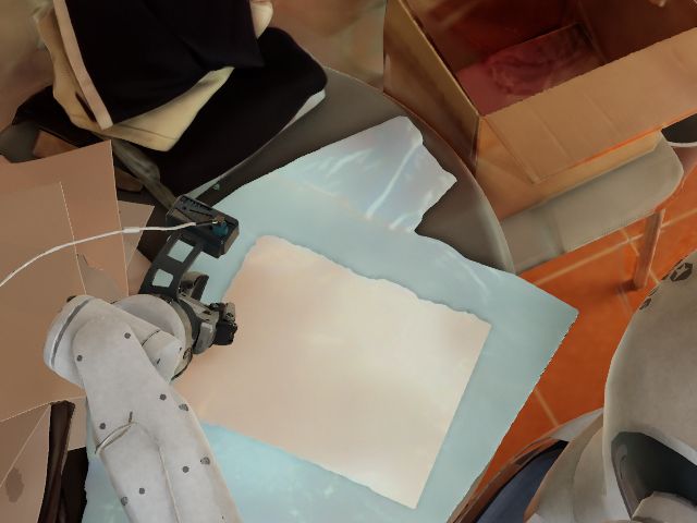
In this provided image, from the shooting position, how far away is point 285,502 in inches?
46.82

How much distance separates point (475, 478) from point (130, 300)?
1.363ft

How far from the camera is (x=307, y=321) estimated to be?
1.271 meters

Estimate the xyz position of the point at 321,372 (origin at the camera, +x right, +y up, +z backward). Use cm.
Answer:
(-2.9, -12.1, -124.7)

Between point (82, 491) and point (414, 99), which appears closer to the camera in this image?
point (82, 491)

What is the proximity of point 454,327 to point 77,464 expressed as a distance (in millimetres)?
433

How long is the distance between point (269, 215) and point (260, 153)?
0.291ft

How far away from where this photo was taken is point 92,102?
1.240 metres

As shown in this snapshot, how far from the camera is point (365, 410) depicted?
1.229 metres

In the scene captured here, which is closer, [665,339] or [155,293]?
[665,339]

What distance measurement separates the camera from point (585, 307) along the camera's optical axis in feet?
6.675

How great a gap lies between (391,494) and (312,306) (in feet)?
0.747

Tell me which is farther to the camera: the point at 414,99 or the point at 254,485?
the point at 414,99

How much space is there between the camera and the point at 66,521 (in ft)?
3.812

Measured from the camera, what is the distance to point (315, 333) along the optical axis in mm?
1265

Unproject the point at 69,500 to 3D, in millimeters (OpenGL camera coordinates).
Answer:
(-293, -251, -1197)

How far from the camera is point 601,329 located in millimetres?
2017
